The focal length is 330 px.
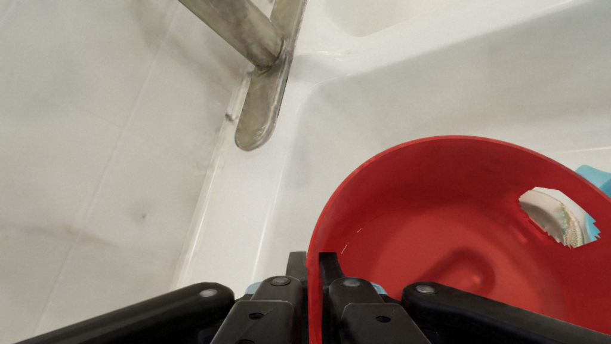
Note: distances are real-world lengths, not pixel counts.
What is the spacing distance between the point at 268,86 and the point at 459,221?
0.272 meters

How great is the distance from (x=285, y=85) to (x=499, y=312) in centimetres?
33.8

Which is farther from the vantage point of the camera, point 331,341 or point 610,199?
point 610,199

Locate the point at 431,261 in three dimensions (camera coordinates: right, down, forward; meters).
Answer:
(0.063, 0.045, 0.164)

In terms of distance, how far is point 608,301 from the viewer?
12.7 cm

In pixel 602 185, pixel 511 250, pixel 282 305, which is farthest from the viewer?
pixel 602 185

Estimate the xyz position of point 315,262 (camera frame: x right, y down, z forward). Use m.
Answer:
(0.005, 0.043, 0.156)

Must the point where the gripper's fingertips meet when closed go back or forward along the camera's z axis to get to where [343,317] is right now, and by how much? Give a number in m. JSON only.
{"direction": "back", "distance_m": 0.067}

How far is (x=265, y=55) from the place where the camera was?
0.379 m

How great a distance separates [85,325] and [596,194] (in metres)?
0.160

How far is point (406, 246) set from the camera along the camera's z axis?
0.167 m

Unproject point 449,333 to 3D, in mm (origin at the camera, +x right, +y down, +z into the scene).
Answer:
(34, 38, 76)

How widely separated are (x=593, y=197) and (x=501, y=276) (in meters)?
0.058

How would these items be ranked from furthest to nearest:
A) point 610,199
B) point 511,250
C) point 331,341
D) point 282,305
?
point 511,250 → point 610,199 → point 331,341 → point 282,305

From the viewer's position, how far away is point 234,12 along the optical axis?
332 millimetres

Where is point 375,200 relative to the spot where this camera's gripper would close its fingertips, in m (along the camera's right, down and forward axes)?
(0.035, -0.027, 0.044)

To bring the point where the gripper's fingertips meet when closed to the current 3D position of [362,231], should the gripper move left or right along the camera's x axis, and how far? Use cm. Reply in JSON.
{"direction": "right", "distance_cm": 2.7}

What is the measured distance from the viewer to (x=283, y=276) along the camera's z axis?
0.091 m

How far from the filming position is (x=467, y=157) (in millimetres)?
142

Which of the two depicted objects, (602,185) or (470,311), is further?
(602,185)

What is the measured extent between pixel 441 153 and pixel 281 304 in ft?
0.351

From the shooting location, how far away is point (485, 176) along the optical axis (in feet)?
0.494

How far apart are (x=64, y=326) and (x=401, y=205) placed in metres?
0.152

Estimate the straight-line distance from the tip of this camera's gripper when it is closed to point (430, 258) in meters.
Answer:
0.068

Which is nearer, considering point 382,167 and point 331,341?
point 331,341

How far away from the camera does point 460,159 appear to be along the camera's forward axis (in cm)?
14.5

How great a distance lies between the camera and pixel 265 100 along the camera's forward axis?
1.216 feet
